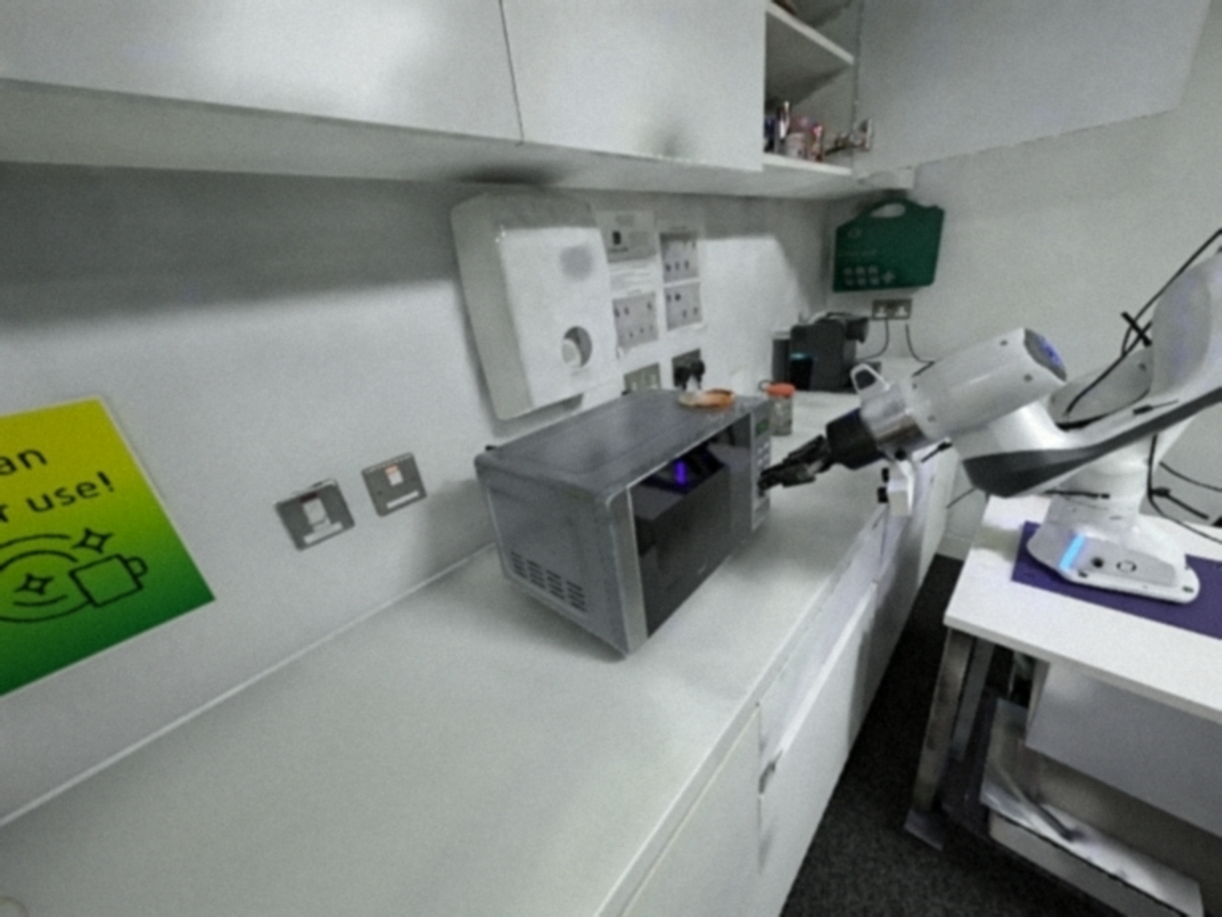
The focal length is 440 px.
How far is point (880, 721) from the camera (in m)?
1.370
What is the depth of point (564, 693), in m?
0.564
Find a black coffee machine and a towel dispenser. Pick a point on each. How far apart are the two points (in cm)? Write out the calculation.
Black coffee machine: at (818, 346), depth ≈ 153.6 cm
Towel dispenser: at (540, 293), depth ≈ 73.2 cm
Difference in the image plane ≈ 85.6 cm
Depth difference = 153.6 - 73.2 = 80.4 cm
Total distance = √(difference in the image plane² + depth difference²) = √(85.6² + 80.4²) = 117.4 cm
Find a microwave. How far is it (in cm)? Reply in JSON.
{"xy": [640, 510], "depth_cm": 54.0}
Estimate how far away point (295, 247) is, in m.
0.596
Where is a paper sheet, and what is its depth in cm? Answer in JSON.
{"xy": [677, 268], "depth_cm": 118.6}
